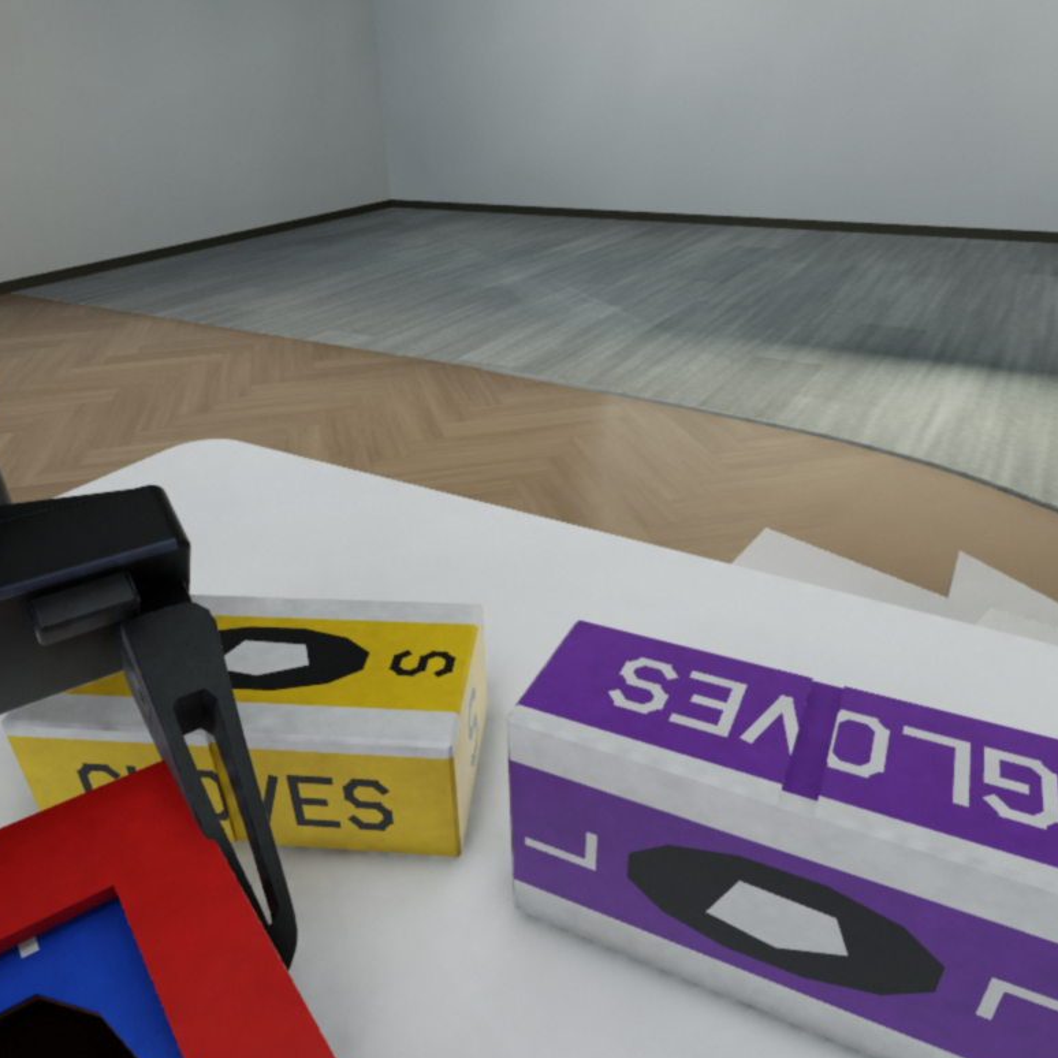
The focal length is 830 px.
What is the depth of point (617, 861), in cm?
19.5
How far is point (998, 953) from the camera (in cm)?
15.7
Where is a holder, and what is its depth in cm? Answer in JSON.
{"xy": [212, 980], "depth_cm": 12.9}
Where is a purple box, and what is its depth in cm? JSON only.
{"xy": [1038, 852], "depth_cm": 15.2}
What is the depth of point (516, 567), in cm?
37.9
